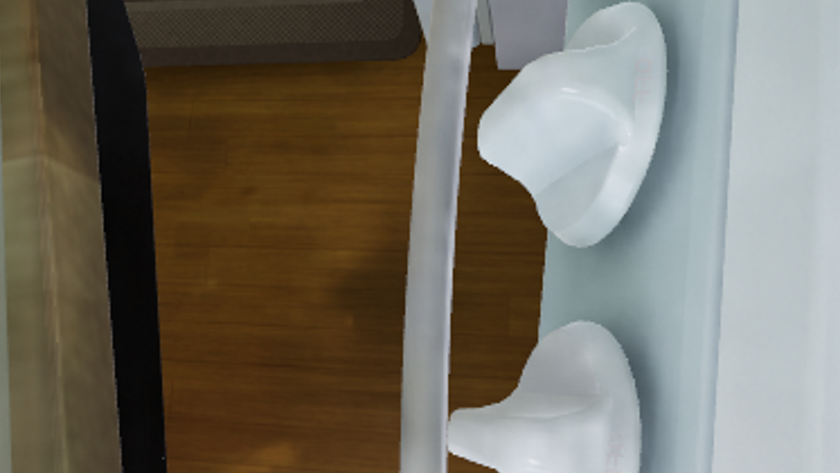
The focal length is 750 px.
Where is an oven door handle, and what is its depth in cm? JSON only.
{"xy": [458, 23], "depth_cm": 26.9}
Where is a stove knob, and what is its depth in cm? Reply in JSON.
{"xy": [561, 152], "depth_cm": 16.4}
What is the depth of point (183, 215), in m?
1.137
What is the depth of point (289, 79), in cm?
113.9
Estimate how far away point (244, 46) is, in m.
1.152
